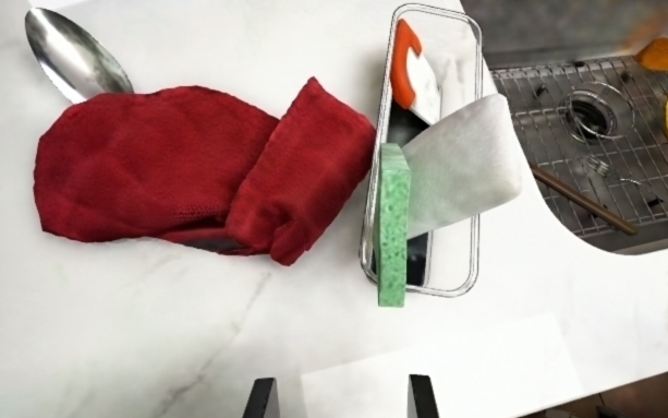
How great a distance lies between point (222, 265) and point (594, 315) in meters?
0.287

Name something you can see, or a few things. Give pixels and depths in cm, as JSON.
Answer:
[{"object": "whitish-grey slab", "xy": [460, 148], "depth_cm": 21.4}, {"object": "green sponge", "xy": [397, 226], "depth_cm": 16.5}, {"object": "sink rack", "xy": [582, 63], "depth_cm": 65.3}, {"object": "red cloth", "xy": [246, 193], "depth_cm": 23.4}, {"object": "silver serving spoon", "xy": [83, 59], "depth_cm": 30.6}]

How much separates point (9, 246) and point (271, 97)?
218 millimetres

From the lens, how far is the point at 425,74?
12.18 inches

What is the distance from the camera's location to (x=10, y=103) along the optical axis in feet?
1.010

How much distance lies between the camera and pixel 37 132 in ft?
0.983

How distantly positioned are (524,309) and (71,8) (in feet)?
1.527

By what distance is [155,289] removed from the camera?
0.852 feet

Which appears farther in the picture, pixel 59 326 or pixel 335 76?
pixel 335 76

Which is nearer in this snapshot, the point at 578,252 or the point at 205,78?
the point at 578,252

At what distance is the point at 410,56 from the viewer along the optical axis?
293 mm

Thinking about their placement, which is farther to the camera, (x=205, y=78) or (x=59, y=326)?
(x=205, y=78)

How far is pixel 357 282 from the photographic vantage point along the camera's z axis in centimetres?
26.8

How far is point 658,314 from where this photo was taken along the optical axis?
0.269 m

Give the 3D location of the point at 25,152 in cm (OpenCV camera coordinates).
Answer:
(-23.2, -4.2, 29.3)

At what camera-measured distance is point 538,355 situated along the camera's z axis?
0.254 m

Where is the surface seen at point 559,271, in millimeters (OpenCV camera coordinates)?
(183, 50, 279)

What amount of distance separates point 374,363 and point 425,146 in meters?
0.154
